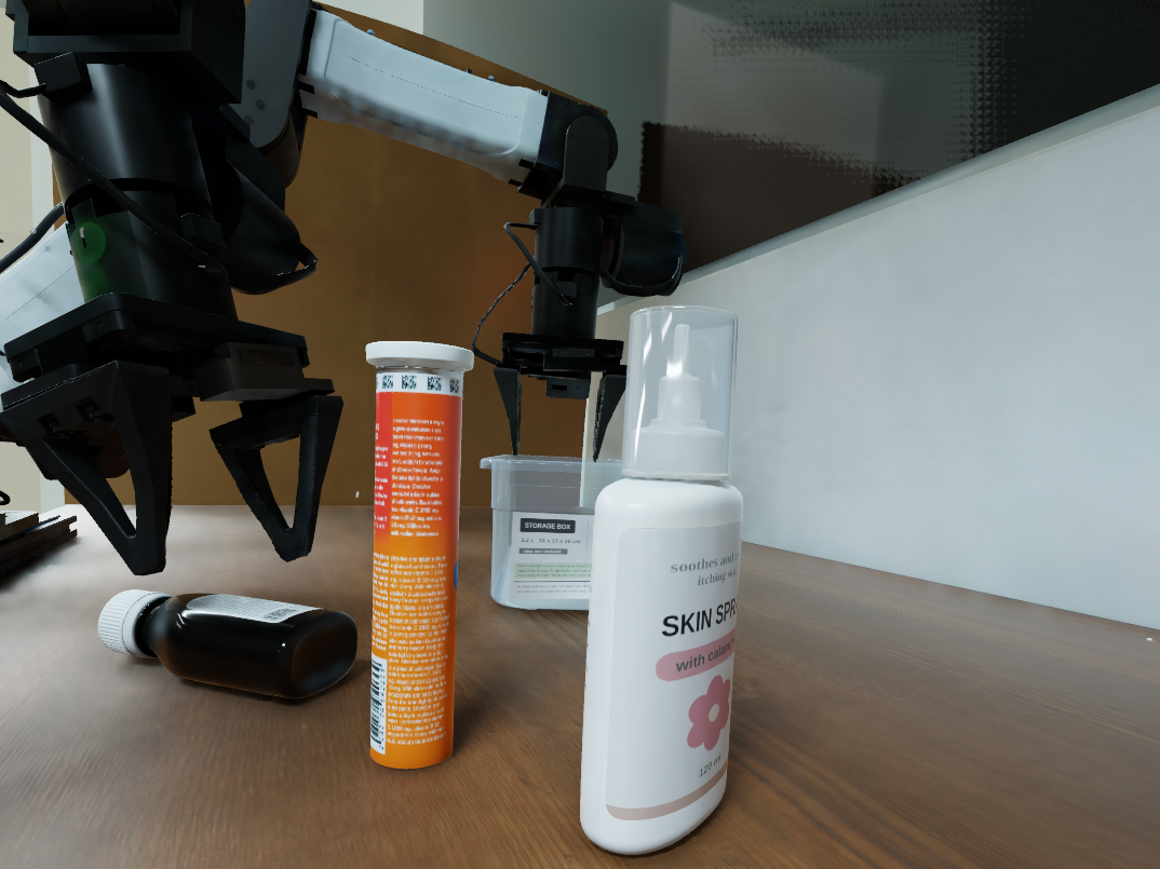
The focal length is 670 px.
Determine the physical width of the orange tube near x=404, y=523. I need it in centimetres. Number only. 2.7
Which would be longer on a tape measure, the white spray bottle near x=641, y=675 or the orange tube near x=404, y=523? orange tube
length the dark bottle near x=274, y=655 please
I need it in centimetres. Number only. 10.3
